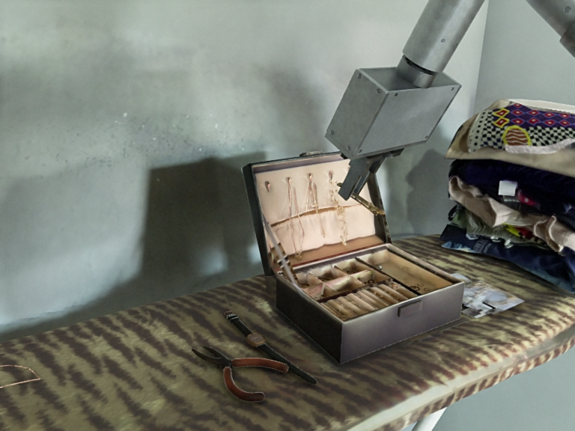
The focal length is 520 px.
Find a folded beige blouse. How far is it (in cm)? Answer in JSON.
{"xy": [483, 209], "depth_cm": 86.0}
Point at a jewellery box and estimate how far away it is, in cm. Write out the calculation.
Position in the image: (302, 209)
Edges: (248, 164), (410, 337)
Size in pixels = sqrt((410 - 248)^2 + (337 - 164)^2) = 237 px
Real size: about 31.0 cm
Distance from the camera = focal length * real size / size in pixels = 520 * 31.0 / 237 = 68.0 cm
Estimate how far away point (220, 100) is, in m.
0.812
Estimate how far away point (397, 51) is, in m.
1.032
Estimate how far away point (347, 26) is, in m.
0.933
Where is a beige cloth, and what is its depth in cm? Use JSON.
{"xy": [547, 136], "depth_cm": 75.8}
